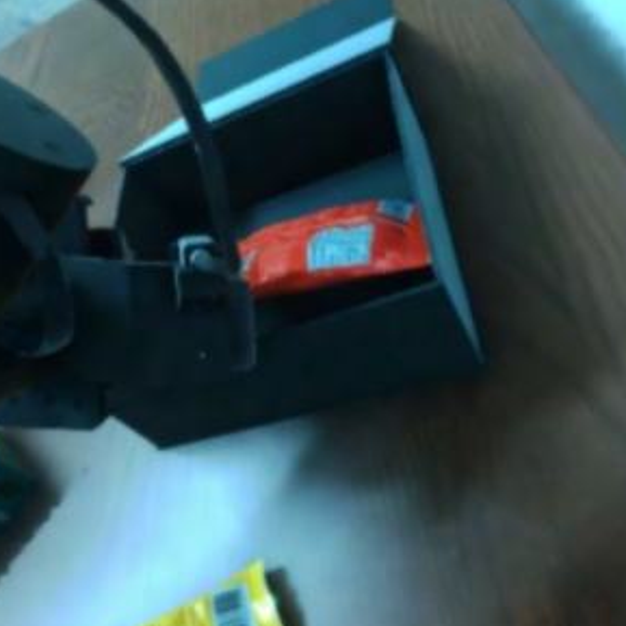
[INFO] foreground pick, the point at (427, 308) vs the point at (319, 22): The point at (427, 308)
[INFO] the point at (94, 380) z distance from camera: 26.1 cm
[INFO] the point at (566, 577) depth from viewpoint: 26.8 cm
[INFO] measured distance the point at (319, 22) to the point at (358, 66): 22.9 cm
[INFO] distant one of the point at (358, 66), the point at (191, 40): The point at (191, 40)
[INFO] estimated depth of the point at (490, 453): 30.5 cm
